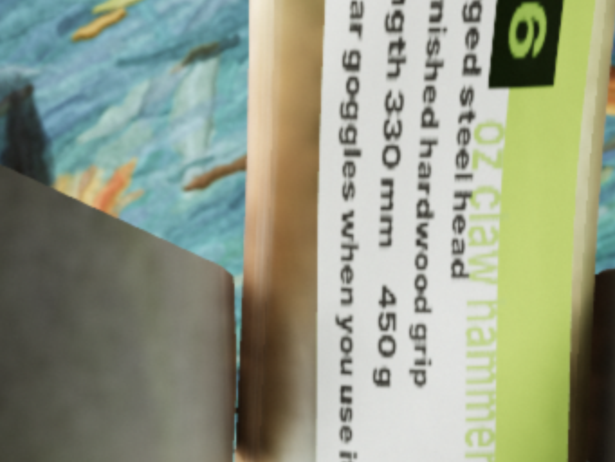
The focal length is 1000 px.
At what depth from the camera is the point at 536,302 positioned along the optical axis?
72 mm

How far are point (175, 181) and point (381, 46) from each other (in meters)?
0.149

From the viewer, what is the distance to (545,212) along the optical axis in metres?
0.071

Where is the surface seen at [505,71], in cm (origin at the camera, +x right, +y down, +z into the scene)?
(1.3, -1.1, 6.6)

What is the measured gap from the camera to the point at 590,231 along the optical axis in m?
0.075

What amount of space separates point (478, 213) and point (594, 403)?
0.073 feet

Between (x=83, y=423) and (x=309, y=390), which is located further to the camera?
(x=309, y=390)

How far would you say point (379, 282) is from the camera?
2.81 inches

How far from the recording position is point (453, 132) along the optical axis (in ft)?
0.221

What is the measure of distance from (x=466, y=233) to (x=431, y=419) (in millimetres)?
14

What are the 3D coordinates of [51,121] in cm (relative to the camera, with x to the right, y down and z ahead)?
(-5.3, -2.3, 20.7)

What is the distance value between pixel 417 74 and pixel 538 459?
3.1cm

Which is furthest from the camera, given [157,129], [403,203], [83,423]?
[157,129]

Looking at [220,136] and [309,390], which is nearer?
[309,390]

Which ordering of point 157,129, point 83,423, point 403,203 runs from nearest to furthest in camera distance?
point 83,423
point 403,203
point 157,129

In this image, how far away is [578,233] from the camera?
0.241ft

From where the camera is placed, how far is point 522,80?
0.219ft

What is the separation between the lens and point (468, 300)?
72 millimetres

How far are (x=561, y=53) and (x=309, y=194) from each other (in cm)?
2.0

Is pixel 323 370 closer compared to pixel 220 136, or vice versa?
pixel 323 370

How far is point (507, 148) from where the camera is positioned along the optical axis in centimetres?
6.8

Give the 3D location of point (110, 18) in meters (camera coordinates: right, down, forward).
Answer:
(-0.040, -0.043, 0.203)
